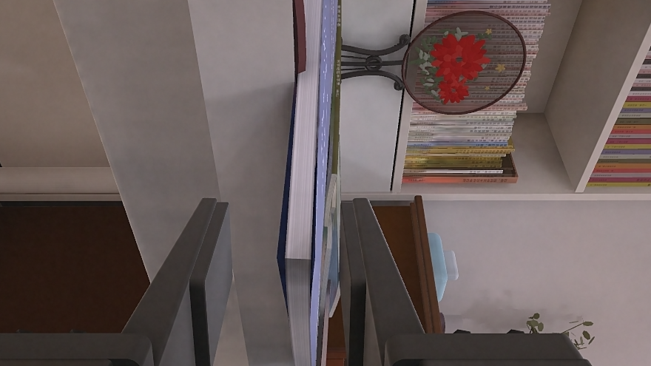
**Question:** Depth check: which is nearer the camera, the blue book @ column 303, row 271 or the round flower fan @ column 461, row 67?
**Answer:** The blue book, I think.

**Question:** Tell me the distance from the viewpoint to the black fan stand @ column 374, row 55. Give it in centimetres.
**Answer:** I'd estimate 111.8 centimetres.

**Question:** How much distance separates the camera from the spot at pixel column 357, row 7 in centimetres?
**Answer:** 107.7 centimetres from the camera.

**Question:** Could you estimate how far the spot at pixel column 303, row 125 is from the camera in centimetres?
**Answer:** Roughly 17.4 centimetres from the viewpoint.

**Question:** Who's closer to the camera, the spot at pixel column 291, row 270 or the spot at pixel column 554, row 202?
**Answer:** The spot at pixel column 291, row 270 is closer to the camera.

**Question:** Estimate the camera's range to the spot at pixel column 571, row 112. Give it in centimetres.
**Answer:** Around 144.9 centimetres.

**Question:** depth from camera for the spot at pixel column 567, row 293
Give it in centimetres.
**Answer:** Depth: 175.3 centimetres.

